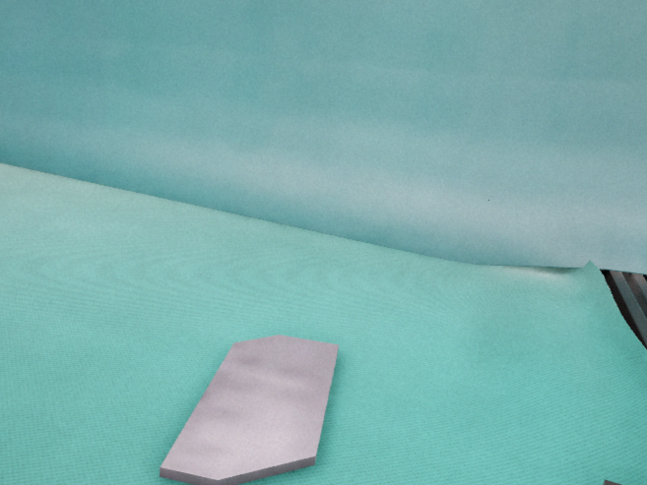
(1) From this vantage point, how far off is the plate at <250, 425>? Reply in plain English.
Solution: Judging by eye, the plate at <250, 425> is 19.7 centimetres from the camera.
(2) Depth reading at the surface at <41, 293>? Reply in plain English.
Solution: The distance from the camera to the surface at <41, 293> is 27.9 centimetres.
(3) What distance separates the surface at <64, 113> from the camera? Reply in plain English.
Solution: Looking through the camera, the surface at <64, 113> is about 51.9 centimetres away.
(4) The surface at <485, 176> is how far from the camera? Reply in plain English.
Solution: Seen from the camera, the surface at <485, 176> lies at a depth of 41.7 centimetres.
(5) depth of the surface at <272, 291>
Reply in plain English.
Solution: Judging by eye, the surface at <272, 291> is 32.3 centimetres from the camera.
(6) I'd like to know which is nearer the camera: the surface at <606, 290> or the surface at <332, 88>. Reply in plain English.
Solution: For the surface at <606, 290> versus the surface at <332, 88>, closer to the camera is the surface at <606, 290>.
